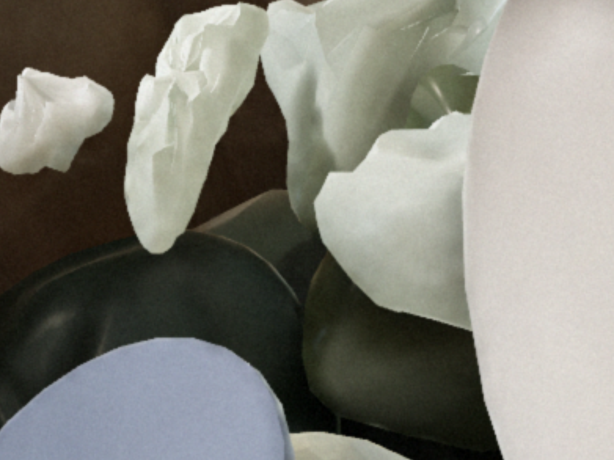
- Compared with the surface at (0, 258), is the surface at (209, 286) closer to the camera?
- yes
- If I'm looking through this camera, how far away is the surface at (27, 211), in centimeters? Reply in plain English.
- Its depth is about 24.5 cm.
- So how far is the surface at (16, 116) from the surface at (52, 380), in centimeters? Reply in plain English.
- They're about 5.4 cm apart.
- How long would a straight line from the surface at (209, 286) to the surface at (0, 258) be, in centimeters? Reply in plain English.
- They're about 13.1 cm apart.
